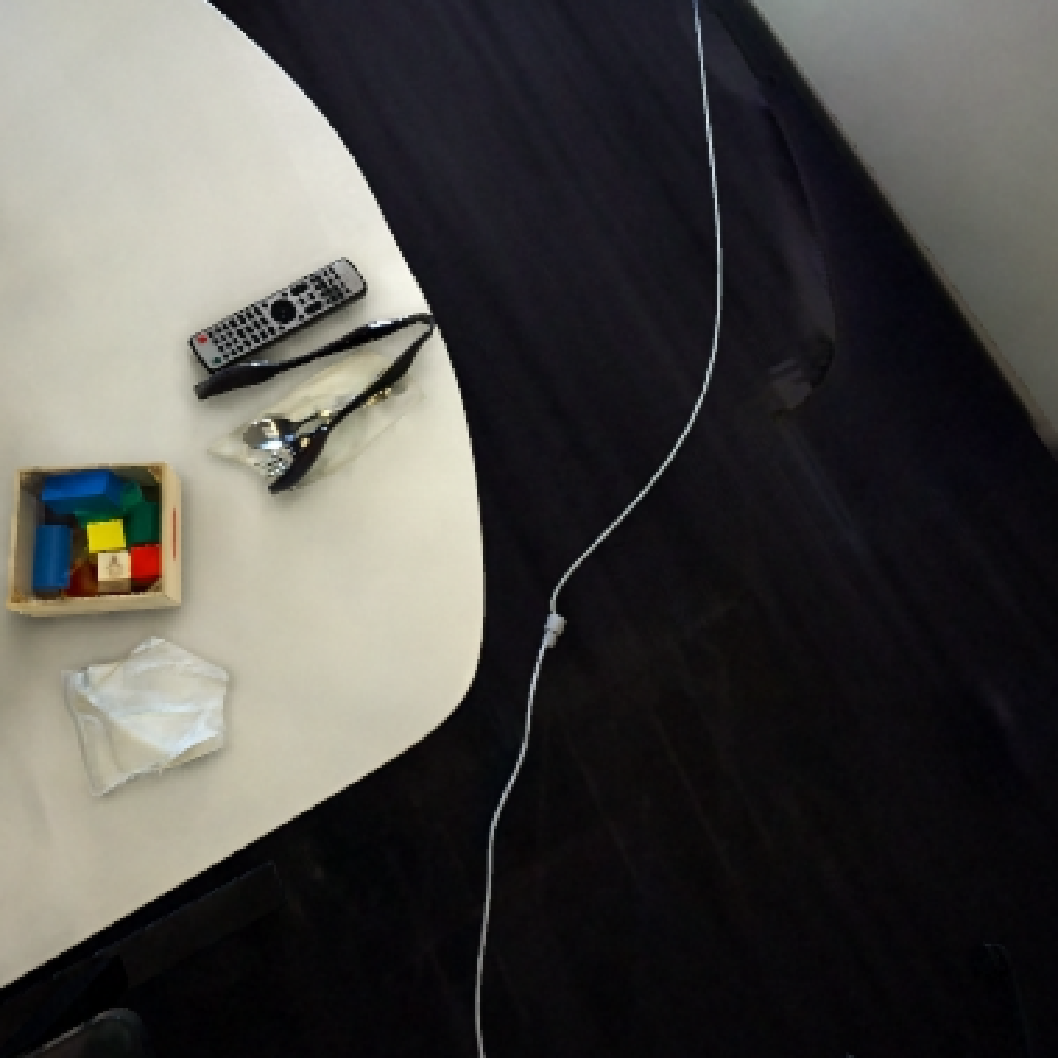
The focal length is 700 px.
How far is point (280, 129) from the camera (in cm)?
86.9
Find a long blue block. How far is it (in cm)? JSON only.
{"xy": [54, 495], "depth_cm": 64.7}
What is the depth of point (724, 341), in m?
1.817
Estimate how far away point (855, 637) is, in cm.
164.1
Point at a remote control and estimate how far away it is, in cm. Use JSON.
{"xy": [244, 328], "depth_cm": 76.1}
